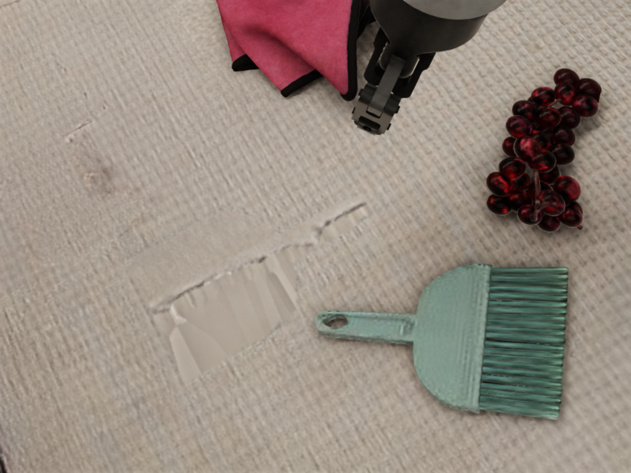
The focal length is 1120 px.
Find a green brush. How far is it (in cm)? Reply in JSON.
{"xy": [436, 337], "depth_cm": 82.9}
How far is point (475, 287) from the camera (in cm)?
84.3
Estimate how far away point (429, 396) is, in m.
0.817
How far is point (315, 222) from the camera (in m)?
0.906
